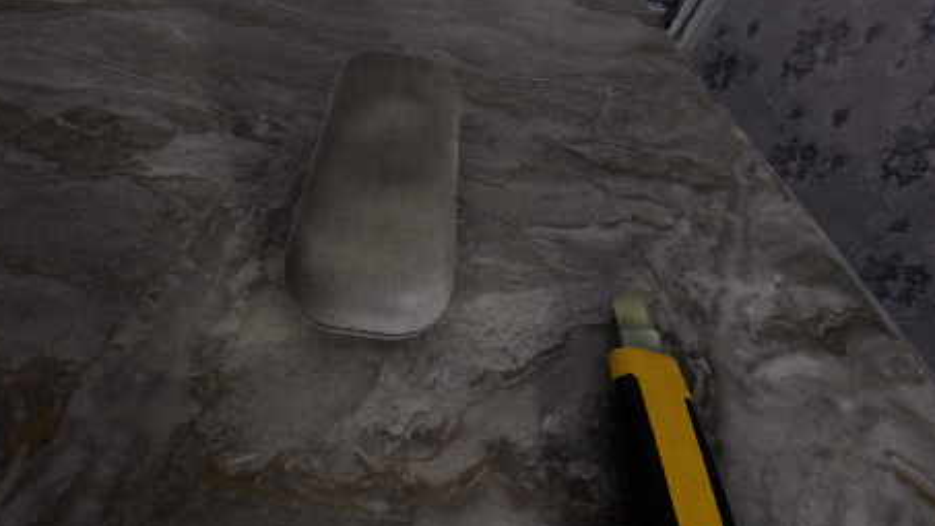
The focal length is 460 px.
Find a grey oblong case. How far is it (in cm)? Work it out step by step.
Location: (393, 232)
Endpoints: (305, 181), (456, 206)
Span in pixels = √((456 - 305)² + (206 - 181)²) = 153 px
True span ≈ 6.0 cm
Depth = focal length · true span / span in pixels = 460 · 6.0 / 153 = 18.0 cm
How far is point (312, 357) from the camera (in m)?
0.17
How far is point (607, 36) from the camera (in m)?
0.36
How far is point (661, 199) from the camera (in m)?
0.27
